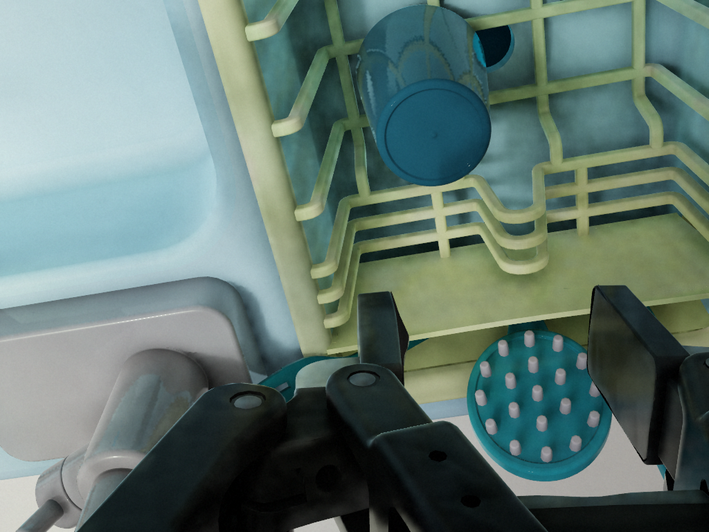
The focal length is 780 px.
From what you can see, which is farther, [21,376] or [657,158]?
[657,158]

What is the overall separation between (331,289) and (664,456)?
0.361 ft

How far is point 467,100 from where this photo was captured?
0.198m

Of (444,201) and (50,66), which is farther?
(444,201)

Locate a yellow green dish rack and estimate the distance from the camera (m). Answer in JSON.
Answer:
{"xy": [446, 285], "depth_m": 0.248}

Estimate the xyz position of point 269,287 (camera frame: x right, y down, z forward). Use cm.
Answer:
(-2.5, 0.6, 22.7)

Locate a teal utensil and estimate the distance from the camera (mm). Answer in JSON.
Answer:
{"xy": [514, 415], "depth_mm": 217}

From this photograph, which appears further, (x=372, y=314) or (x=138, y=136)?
(x=138, y=136)

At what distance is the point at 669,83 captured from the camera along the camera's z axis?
0.235 m

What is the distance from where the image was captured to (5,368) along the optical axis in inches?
8.84

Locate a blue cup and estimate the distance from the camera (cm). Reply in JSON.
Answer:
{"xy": [441, 134], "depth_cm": 20.4}

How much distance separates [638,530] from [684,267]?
0.157m

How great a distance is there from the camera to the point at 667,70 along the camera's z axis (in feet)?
0.791

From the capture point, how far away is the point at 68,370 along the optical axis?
0.225 m

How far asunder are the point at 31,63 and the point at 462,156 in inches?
5.75

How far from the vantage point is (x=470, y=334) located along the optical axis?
252mm

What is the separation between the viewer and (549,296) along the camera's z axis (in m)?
0.231

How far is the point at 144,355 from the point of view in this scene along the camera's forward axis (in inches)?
8.57

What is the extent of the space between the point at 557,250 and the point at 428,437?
164mm

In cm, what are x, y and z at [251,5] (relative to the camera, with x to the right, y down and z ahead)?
(-2.6, -6.6, 19.7)
